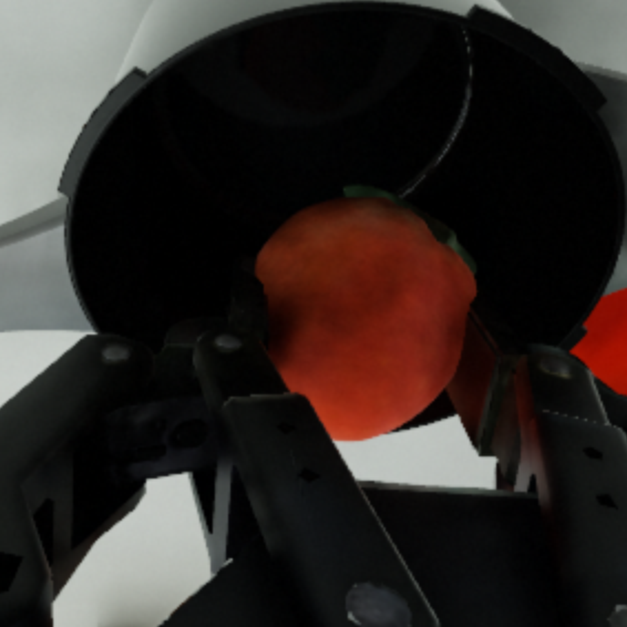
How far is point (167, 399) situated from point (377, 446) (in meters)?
0.223

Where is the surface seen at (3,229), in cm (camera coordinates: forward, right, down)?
(15.7, -7.0, -1.9)

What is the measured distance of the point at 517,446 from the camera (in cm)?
13.5

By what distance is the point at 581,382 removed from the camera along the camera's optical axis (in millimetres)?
127

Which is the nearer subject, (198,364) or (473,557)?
(473,557)

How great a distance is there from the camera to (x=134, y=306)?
0.588 feet

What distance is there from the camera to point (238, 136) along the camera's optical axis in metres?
0.216

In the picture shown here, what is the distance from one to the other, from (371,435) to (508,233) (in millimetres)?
74

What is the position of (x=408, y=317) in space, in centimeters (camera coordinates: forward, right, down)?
(14.4, 1.8, 0.0)

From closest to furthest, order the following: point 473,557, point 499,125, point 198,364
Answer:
1. point 473,557
2. point 198,364
3. point 499,125

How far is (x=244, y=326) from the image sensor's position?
5.27 inches

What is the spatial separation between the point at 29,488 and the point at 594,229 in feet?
0.405

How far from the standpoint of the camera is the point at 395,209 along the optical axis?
15.3 centimetres

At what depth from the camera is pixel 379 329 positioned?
0.143 metres

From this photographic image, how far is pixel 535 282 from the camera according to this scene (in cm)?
18.4

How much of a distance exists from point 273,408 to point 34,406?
0.033 meters

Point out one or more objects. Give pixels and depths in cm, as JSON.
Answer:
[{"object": "red toy fruit", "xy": [329, 266], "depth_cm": 14.5}]

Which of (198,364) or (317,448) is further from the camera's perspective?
(198,364)
